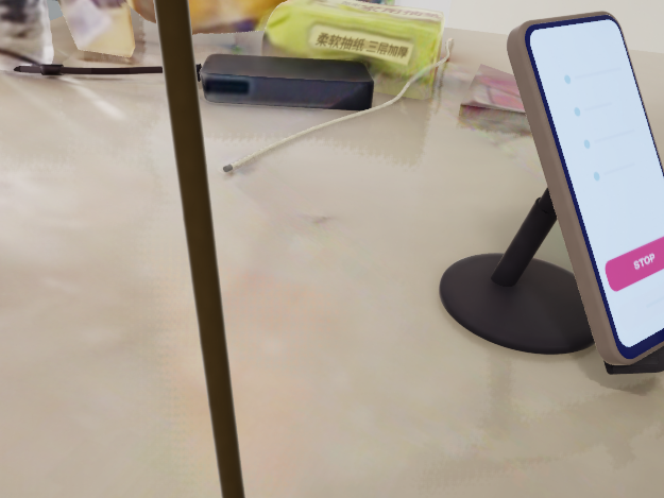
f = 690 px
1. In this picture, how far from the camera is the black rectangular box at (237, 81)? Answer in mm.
657 mm
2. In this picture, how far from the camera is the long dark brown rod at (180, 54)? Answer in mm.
75 mm
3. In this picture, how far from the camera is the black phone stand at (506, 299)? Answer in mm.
399 mm
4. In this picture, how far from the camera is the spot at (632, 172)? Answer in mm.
347 mm
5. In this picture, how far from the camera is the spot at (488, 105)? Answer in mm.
686 mm
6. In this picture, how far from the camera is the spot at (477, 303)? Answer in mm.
395 mm
